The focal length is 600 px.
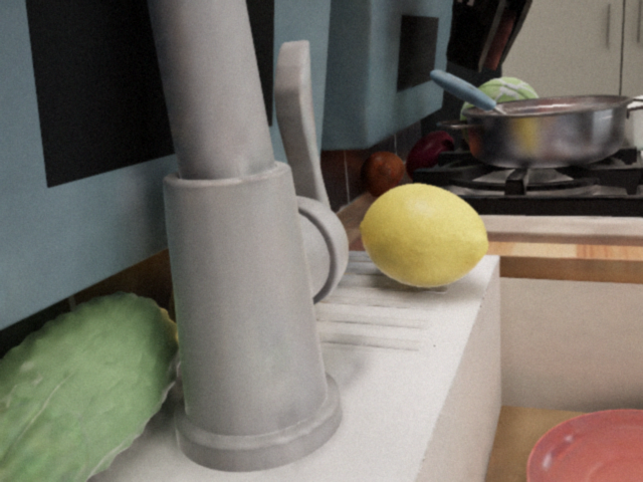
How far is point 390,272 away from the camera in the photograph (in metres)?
0.258

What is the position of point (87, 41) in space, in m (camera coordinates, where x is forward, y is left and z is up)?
(0.145, 0.057, 0.048)

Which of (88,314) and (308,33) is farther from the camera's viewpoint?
(308,33)

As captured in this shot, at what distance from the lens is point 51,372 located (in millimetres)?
144

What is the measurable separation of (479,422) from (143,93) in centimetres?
18.3

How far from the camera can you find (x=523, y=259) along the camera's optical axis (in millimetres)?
295

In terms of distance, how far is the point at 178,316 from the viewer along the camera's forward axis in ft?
0.524

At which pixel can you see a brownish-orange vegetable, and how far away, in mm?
[387,164], 433 mm

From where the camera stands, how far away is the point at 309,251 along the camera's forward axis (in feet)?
0.569

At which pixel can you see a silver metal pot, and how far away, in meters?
(587, 134), 0.323 meters

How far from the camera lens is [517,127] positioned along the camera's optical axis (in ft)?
1.085

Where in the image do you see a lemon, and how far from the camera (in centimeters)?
[421,254], 24.1 centimeters

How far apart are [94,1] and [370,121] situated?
231 millimetres

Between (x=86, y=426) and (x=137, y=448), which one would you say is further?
(x=137, y=448)

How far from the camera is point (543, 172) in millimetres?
384

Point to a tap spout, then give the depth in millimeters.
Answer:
(220, 46), 140 millimeters

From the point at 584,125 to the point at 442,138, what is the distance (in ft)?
0.514

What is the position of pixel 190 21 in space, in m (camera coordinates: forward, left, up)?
(0.137, 0.030, 0.050)

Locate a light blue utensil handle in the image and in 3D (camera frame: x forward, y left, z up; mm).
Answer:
(462, 90), at (382, -90, 96)

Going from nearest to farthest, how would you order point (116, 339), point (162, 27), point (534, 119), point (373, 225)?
point (162, 27) → point (116, 339) → point (373, 225) → point (534, 119)

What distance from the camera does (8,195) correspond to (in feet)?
0.432

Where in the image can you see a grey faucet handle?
[302, 128]

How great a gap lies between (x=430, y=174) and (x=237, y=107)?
23.9 cm
